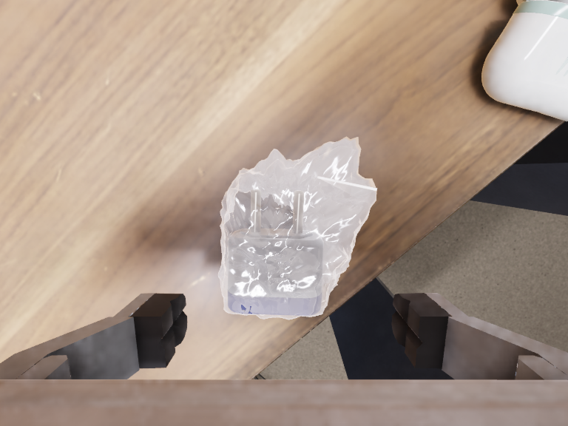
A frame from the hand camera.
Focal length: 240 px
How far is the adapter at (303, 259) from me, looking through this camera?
~99 millimetres
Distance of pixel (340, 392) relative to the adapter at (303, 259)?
~62 millimetres
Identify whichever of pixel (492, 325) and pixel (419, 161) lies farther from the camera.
pixel (419, 161)
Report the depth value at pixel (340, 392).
~38 millimetres
